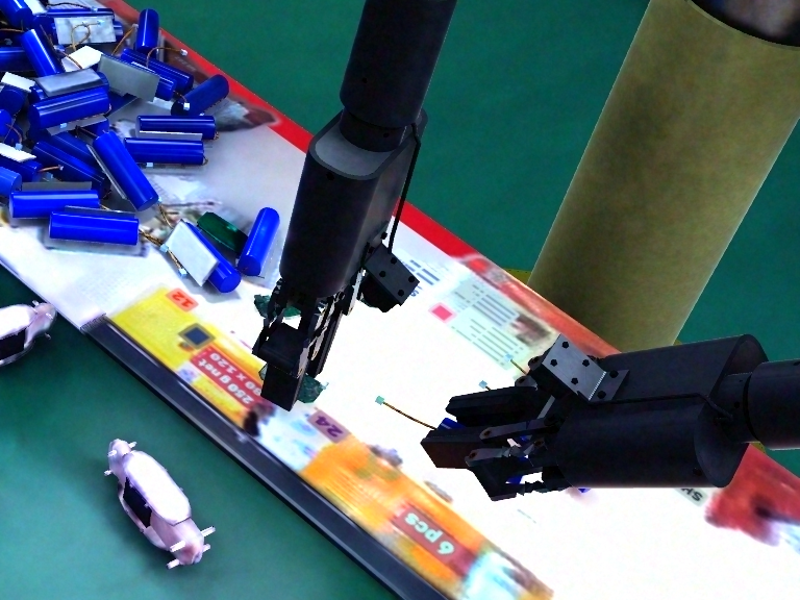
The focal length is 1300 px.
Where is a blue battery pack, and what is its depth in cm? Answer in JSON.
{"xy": [181, 235], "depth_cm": 97.1}
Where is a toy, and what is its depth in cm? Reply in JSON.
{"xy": [16, 324], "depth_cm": 84.5}
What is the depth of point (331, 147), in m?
0.720
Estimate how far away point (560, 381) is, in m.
0.739
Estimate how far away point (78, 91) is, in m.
1.030
